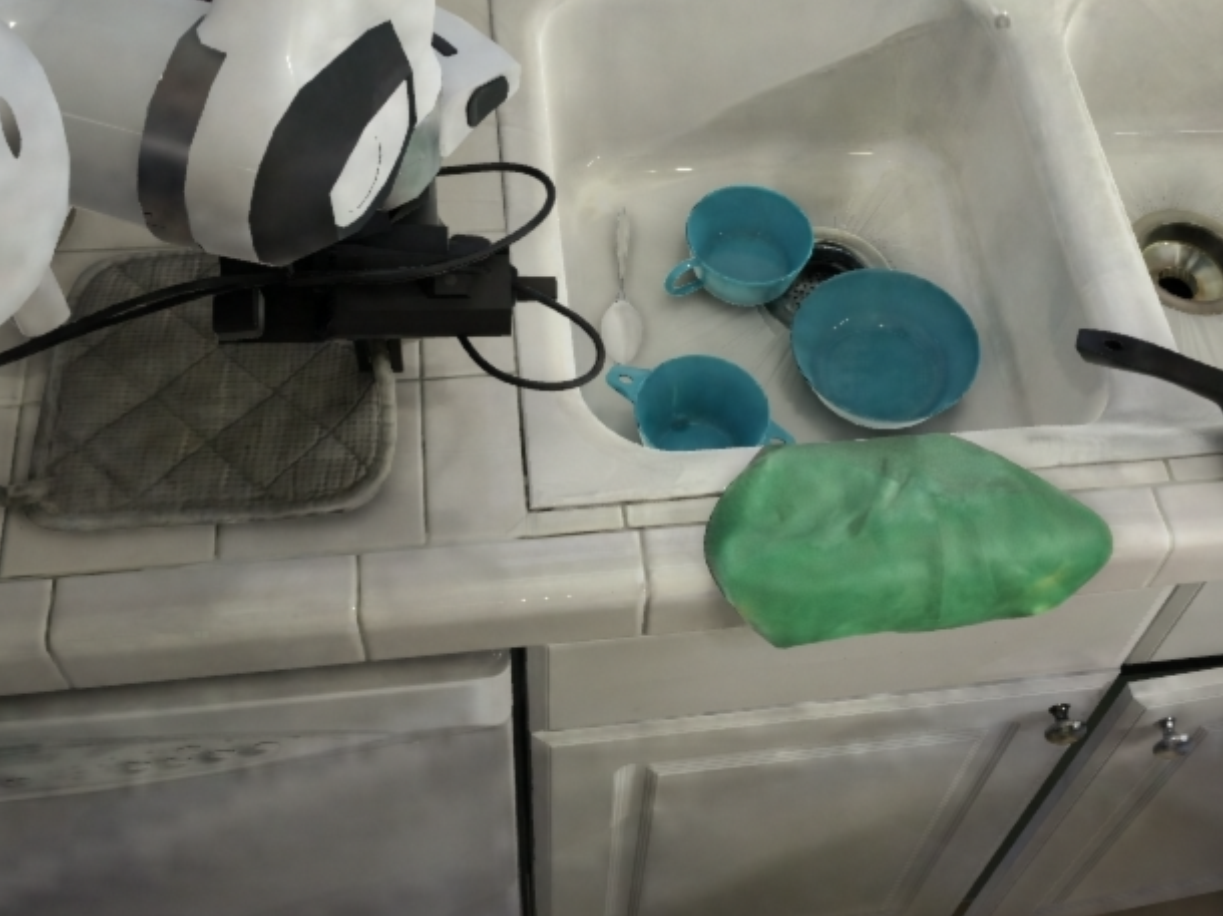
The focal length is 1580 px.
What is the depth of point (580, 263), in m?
1.26
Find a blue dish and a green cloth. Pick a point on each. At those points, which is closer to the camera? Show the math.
Blue dish: at (909, 323), depth: about 125.5 cm
Green cloth: at (800, 536), depth: about 89.7 cm
Compare the depths: 89.7 < 125.5
Closer to the camera: green cloth
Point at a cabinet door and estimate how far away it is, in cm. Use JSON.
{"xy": [1153, 790], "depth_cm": 130.1}
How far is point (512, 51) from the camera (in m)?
1.11
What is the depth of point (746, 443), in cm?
115.9
